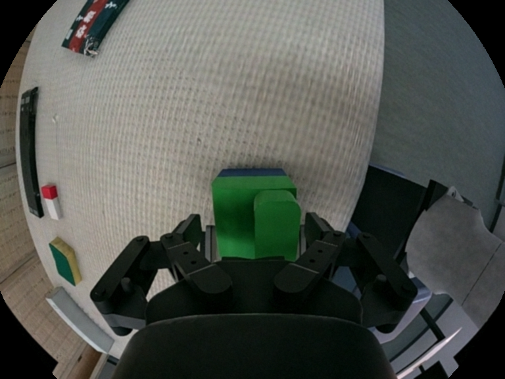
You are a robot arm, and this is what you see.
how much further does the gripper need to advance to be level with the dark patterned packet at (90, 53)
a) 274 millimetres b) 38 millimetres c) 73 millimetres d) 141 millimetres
b
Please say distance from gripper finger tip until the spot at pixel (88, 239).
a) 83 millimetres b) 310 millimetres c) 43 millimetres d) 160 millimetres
b
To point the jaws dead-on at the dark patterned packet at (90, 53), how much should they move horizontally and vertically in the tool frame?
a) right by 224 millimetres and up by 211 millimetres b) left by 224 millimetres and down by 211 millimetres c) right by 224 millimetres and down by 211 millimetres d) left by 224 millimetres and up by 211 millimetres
d
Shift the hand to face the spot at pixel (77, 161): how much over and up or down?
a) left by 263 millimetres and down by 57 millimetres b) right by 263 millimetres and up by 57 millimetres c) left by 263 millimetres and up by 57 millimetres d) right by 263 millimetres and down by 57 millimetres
c
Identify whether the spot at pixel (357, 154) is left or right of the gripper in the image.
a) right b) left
a
